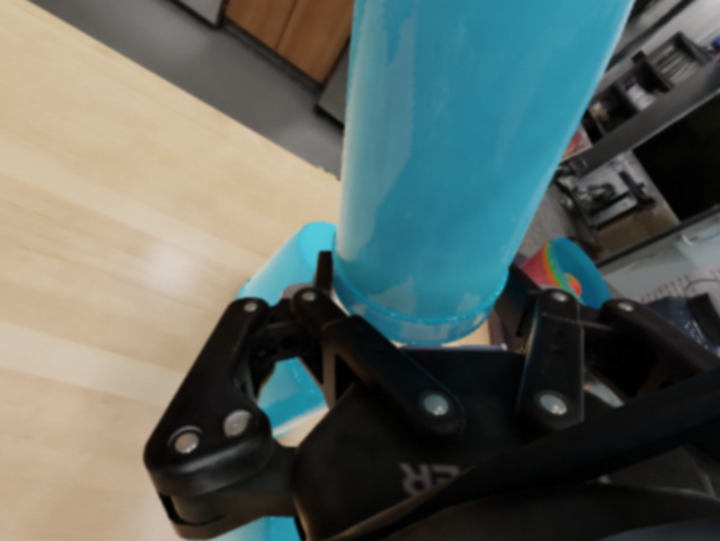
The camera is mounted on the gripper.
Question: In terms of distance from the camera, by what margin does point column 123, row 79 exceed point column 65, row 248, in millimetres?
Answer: 102mm farther.

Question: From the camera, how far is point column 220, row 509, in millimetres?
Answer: 70mm, roughly.

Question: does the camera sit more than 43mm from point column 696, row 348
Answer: Yes

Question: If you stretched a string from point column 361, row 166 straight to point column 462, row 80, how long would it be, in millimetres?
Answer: About 34mm, straight-line.

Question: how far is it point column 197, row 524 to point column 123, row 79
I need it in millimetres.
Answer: ~440mm

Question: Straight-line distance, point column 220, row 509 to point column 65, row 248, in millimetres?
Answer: That's roughly 276mm.

